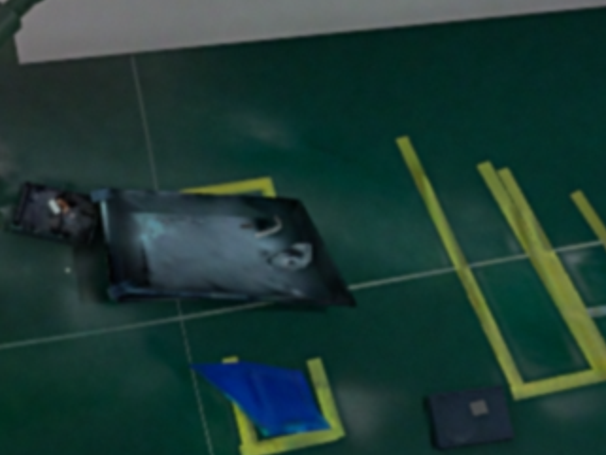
Q: I'm wondering how far the black tray at pixel x=210, y=269 is from the spot at x=155, y=423. Roughly is fine. Reply in plain English.
A: The direct distance between the spot at x=155, y=423 and the black tray at pixel x=210, y=269 works out to 1 ft.
Q: Is the spot at x=250, y=223 in excess of 10 ft from the lens? Yes or no?
A: No
Q: Please determine how far apart the spot at x=382, y=223 and the spot at x=250, y=223 are. Roughly is fine. Reply in plain English.
A: A straight line from the spot at x=382, y=223 to the spot at x=250, y=223 would be 1 ft long.
Q: How far away does the blue sheet at pixel x=286, y=401 sit from the point where this was shot? Roughly is fine. Reply in plain English.
A: The scene depth at the blue sheet at pixel x=286, y=401 is 7 ft.
Q: In this image, is the spot at x=155, y=423 over 15 ft away from the camera? Yes or no?
A: No
Q: Are the camera and the spot at x=382, y=223 less than 4 ft apart? Yes or no?
A: No
Q: In three-dimensional space, how far apart are the blue sheet at pixel x=286, y=401 and the spot at x=210, y=235? Roughly is fine. Reply in plain English.
A: Taking depth into account, the blue sheet at pixel x=286, y=401 and the spot at x=210, y=235 are 1 ft apart.
